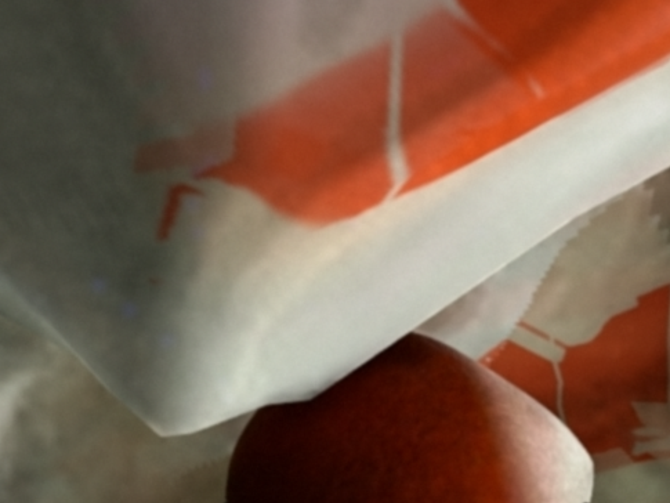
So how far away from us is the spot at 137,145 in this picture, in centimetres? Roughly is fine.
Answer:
11
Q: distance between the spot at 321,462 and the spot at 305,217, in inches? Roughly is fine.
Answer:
2
